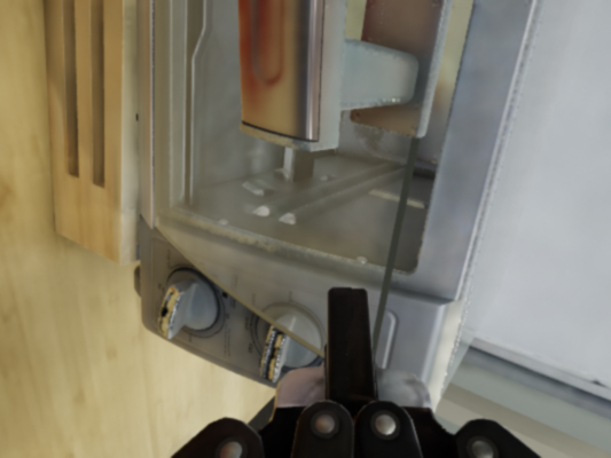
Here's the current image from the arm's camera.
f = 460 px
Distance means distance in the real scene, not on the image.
- direct distance the spot at pixel (70, 457)–the spot at pixel (261, 14): 40.6 cm
- direct distance the spot at pixel (443, 10)–the spot at pixel (122, 104): 18.5 cm
- direct distance the spot at pixel (299, 136)–the spot at pixel (375, 85): 2.6 cm
